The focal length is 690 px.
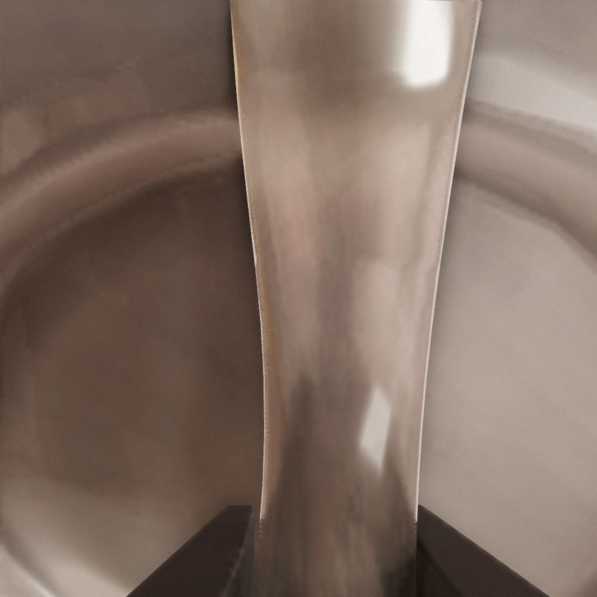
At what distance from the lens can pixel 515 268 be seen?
72mm

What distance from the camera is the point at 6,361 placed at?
0.078 m

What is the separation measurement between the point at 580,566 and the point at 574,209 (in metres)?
0.057

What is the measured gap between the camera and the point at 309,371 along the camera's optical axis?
0.050m

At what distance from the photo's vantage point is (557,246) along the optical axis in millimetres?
70

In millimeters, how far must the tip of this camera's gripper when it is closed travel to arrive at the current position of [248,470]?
17

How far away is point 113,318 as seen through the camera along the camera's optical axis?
0.246ft

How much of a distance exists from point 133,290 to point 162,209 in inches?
0.41

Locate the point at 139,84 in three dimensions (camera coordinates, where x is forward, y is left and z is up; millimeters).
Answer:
(53, 12, 16)

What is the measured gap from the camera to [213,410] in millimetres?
83

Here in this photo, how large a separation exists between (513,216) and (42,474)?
0.211 ft

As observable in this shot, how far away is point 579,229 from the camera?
69mm

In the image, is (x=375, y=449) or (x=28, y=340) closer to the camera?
(x=375, y=449)

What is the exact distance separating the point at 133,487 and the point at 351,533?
0.045 meters

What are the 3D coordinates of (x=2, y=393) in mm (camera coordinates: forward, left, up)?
(80, 34, -11)

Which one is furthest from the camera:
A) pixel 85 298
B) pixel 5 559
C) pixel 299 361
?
pixel 5 559

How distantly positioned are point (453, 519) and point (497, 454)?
1.3cm

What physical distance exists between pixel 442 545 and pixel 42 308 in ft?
0.153

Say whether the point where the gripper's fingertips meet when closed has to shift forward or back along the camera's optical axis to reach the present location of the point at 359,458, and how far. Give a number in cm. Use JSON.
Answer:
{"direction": "back", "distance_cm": 2.5}

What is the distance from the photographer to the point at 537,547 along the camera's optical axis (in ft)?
0.312

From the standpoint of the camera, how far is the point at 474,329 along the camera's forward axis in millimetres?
76

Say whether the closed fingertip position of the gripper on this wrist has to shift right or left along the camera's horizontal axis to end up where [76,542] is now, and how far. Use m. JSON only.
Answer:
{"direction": "left", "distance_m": 0.033}

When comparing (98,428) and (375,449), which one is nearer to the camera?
(375,449)

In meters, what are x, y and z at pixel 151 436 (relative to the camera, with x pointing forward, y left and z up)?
(0.085, 0.018, -0.017)

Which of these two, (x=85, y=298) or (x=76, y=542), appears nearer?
(x=85, y=298)

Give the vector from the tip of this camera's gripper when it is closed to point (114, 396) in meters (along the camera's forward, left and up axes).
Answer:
(0.005, 0.024, 0.017)

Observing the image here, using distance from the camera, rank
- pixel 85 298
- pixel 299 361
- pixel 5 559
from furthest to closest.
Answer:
pixel 5 559, pixel 85 298, pixel 299 361
